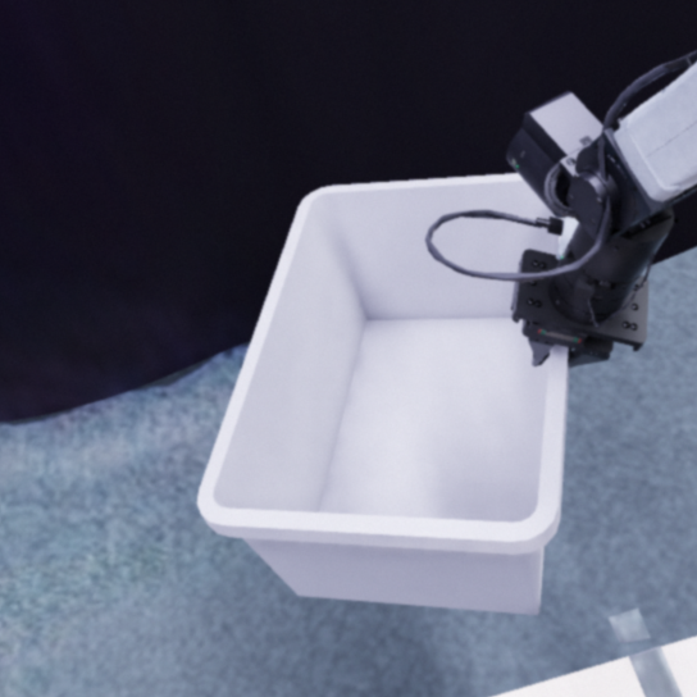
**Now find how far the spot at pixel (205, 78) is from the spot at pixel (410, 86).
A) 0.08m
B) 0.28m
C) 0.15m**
B

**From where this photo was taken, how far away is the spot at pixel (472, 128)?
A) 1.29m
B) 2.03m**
A

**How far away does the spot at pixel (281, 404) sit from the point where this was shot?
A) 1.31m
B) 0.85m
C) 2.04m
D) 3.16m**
B

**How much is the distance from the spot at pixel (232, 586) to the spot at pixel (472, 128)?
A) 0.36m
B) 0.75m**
B

